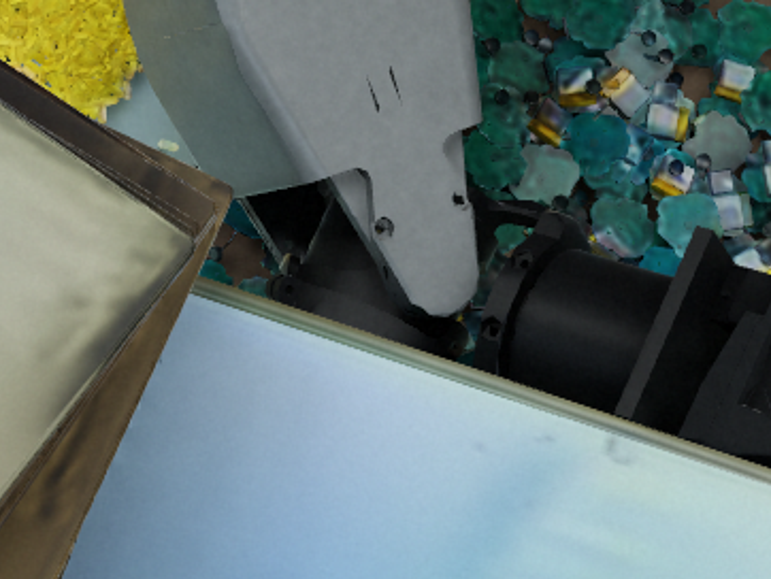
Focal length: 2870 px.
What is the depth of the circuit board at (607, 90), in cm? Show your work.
True size ≈ 4.3 cm
Endpoints: (541, 63), (647, 106)
Size in pixels = sqrt((647 - 541)^2 + (106 - 63)^2) = 114 px
Distance = focal length * true size / size in pixels = 2870 * 4.3 / 114 = 108.3 cm
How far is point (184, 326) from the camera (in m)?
0.624
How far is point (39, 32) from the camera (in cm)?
110.9
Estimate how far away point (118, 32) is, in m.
1.112
